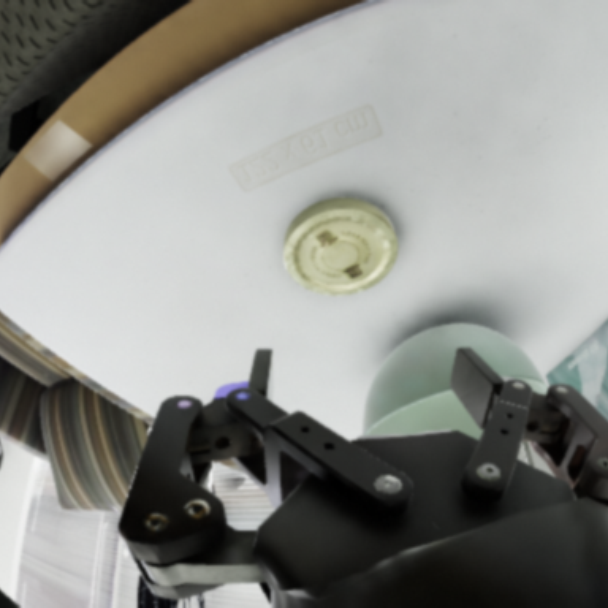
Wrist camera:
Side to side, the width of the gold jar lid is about 2.5 inches.
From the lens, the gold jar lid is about 7.6 inches away.
